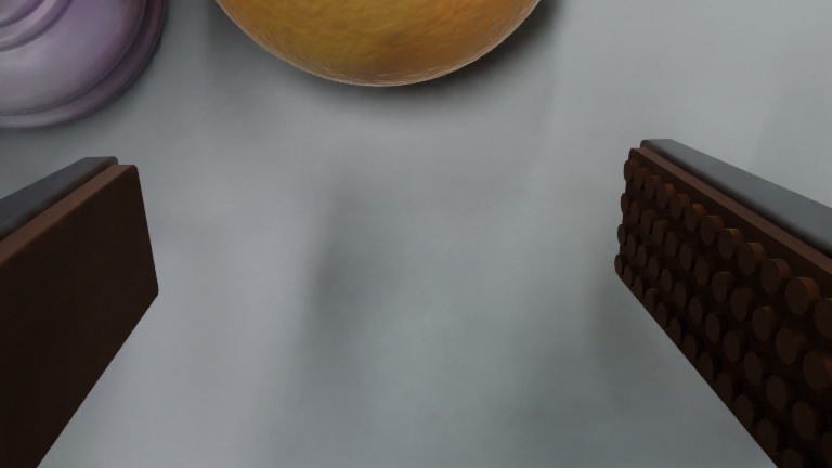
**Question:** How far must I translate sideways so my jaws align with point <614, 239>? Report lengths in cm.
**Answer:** 6.5 right

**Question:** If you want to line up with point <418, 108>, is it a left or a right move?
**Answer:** right

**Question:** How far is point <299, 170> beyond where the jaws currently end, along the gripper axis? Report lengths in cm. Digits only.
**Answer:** 8.1

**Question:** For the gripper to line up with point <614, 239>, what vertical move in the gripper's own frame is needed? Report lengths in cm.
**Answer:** 3.5 down

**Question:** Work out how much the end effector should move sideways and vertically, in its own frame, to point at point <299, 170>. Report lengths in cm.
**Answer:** 2.3 left, 1.6 down

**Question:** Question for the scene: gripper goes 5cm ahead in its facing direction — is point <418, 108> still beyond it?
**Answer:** Yes.

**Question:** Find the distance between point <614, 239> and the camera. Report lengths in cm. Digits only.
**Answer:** 18.5

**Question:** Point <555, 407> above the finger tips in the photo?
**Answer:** No.

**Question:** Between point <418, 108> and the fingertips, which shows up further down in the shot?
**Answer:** The fingertips.

